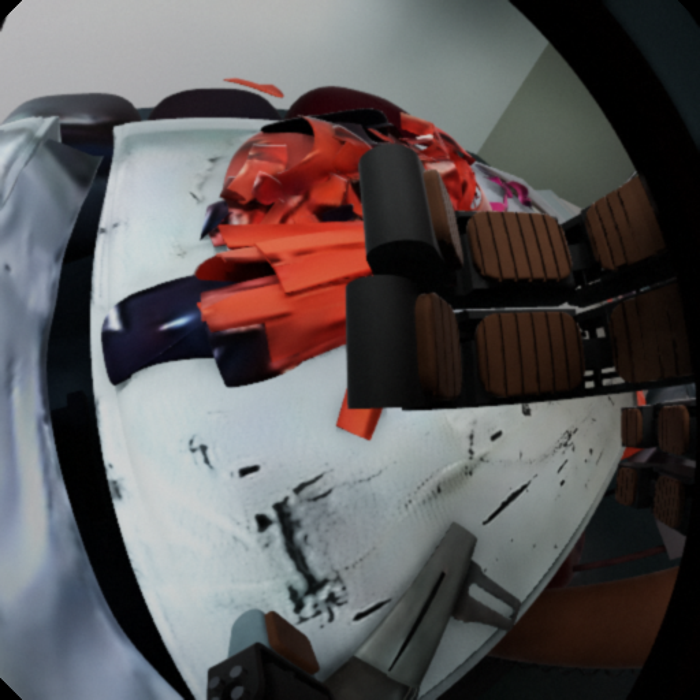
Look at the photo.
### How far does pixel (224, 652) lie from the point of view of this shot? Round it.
Somewhere near 4 inches.

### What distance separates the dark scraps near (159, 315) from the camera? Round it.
The camera is 7 inches from the dark scraps near (159, 315).

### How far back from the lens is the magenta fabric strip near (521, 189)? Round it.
It's 25 inches away.

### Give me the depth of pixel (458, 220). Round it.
Maybe 3 inches.

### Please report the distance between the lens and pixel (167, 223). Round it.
I'd estimate 9 inches.

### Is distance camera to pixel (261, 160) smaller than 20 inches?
Yes.

